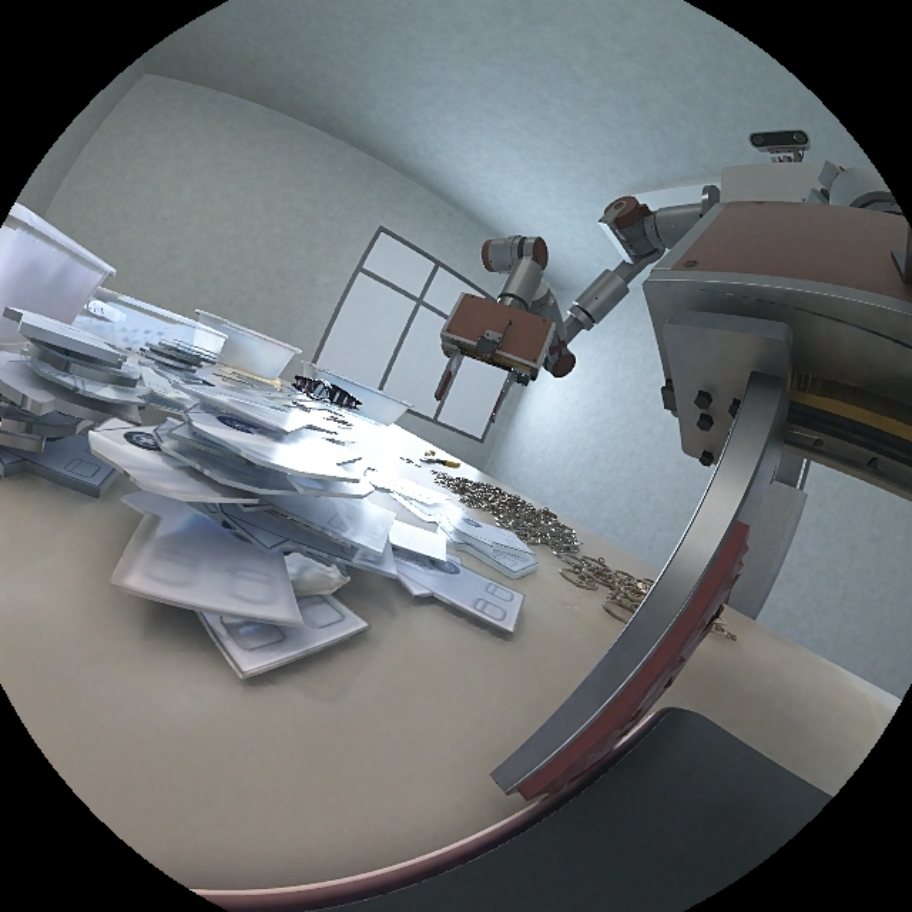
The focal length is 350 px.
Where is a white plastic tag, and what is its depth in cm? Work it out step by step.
Location: (480, 536)
Opposite edges: (435, 517), (537, 556)
Span in the image = √((537 − 435)² + (556 − 517)²) = 109 px
Actual span ≈ 5.8 cm
Depth = focal length × actual span / span in the image = 350 × 5.8 / 109 = 18.6 cm
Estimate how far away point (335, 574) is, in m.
0.081
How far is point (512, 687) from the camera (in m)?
0.072
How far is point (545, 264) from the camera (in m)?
0.531
